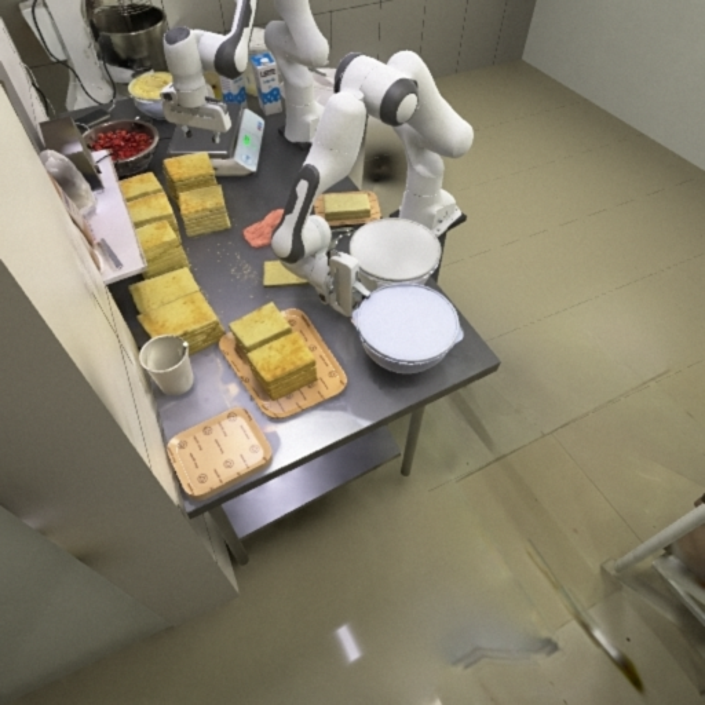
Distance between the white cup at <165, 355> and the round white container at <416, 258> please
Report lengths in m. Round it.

roughly 0.7 metres

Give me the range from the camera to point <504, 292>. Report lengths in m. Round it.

roughly 2.7 metres

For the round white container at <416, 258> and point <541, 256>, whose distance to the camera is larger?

point <541, 256>

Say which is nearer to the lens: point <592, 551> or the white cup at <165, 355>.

the white cup at <165, 355>

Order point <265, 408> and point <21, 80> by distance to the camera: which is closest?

point <265, 408>

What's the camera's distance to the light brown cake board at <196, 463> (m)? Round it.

roughly 1.2 metres

